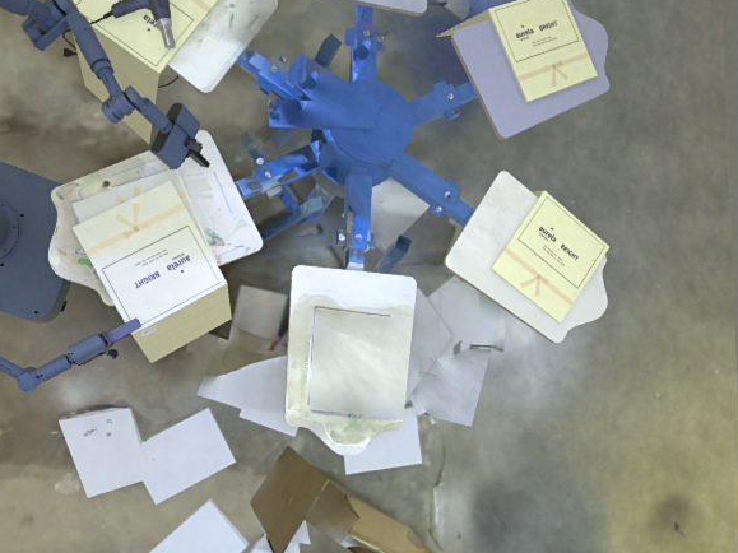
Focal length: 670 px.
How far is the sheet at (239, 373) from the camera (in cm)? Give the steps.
True span ≈ 32.0 cm
Edges: (227, 405), (254, 334)
Span in pixels = √((254 − 227)² + (405 − 334)²) = 76 px
Distance = focal length × true span ÷ span in pixels = 670 × 32.0 ÷ 76 = 282.1 cm
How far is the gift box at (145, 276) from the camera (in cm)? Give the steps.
True span ≈ 29.4 cm
Edges: (110, 296), (205, 243)
Span in pixels = √((205 − 110)² + (296 − 243)²) = 109 px
Distance = focal length × true span ÷ span in pixels = 670 × 29.4 ÷ 109 = 180.7 cm
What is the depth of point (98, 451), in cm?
266.2
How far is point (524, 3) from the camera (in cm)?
224.9
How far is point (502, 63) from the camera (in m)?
2.222
